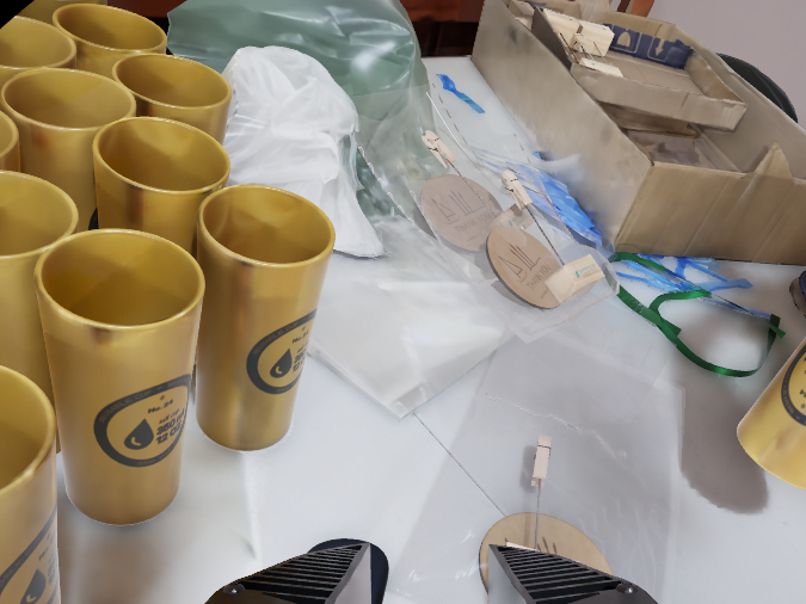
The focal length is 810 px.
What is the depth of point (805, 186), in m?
0.757
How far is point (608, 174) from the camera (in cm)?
73.8
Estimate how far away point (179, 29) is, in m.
0.643
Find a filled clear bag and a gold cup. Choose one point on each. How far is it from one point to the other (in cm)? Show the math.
Filled clear bag: pixel (511, 219), depth ≈ 65.1 cm
Gold cup: pixel (259, 300), depth ≈ 38.0 cm
Offset in the image plane ≈ 16.7 cm
Depth offset = 65.1 − 38.0 = 27.1 cm
Distance = √(offset in the image plane² + depth offset²) = √(16.7² + 27.1²) = 31.8 cm
